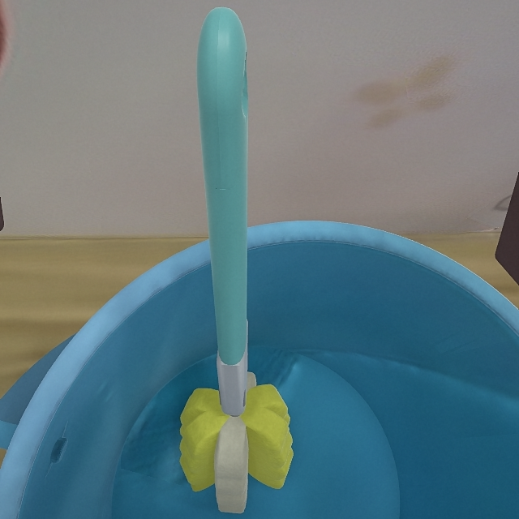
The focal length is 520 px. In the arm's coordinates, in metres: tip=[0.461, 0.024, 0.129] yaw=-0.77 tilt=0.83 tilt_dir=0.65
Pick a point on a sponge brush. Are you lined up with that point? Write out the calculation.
Sponge brush: at (229, 440)
Going straight down, the gripper lands at: (225, 270)
Error right in the picture ≈ 0.018 m
Error up in the picture ≈ -0.041 m
Picture right, in the arm's axes = (cos(yaw), sin(yaw)) = (cos(-0.77), sin(-0.77)) = (0.718, -0.696)
Picture up, in the arm's axes = (-sin(yaw), cos(yaw)) = (0.696, 0.718)
Move = error right × picture right + error up × picture up = 0.018 × (0.718, -0.696) + (-0.041) × (0.696, 0.718) = (-0.016, -0.042) m
Target = tip + move = (0.461, 0.024) + (-0.016, -0.042) = (0.445, -0.018) m
Distance to move = √((-0.016)² + (-0.042)²) = 0.045 m
Lined up (within 0.02 m)? 0.045 ≥ 0.02, so no
